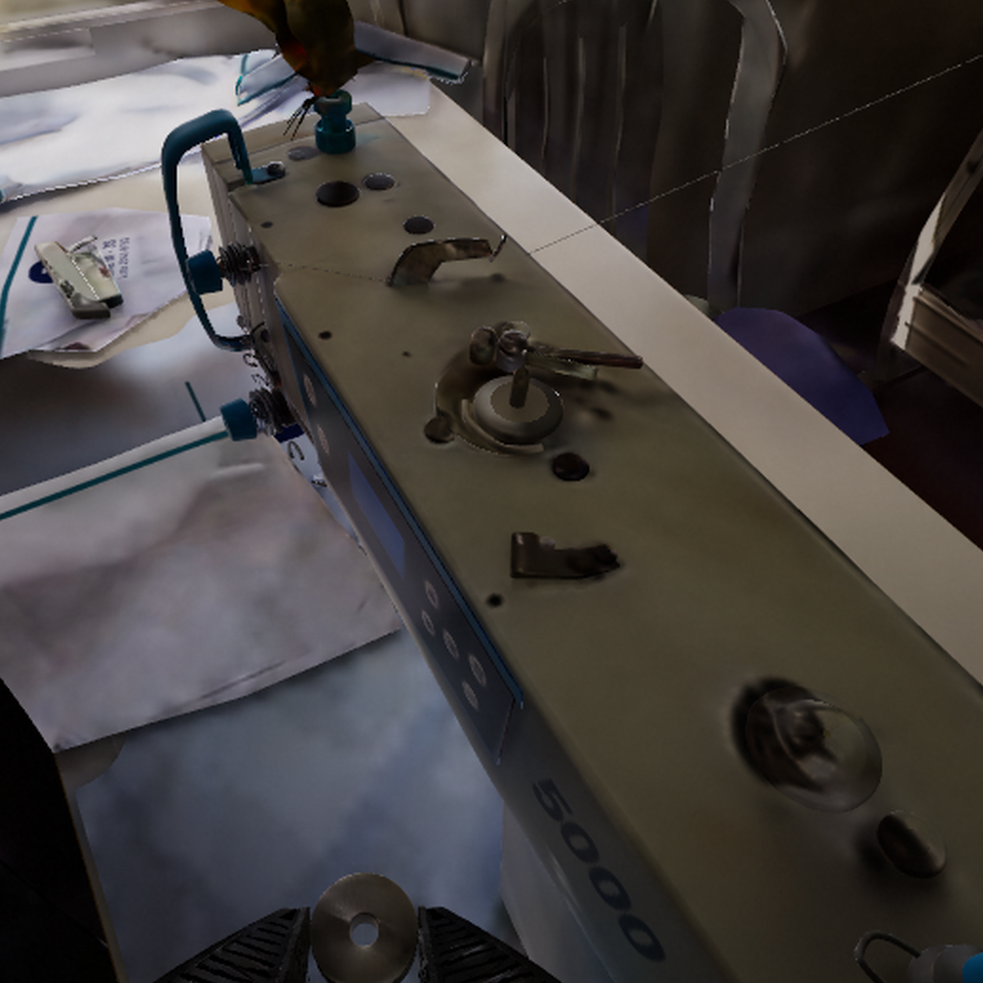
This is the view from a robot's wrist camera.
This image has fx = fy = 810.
(1) The large white pocket seen at column 246, row 594 is on the left or the right of the end effector?
Solution: left
(2) How far does the hand need to go straight ahead to be even with the large white pocket seen at column 246, row 594? [cm] Leave out the unit.
Solution: 30.6
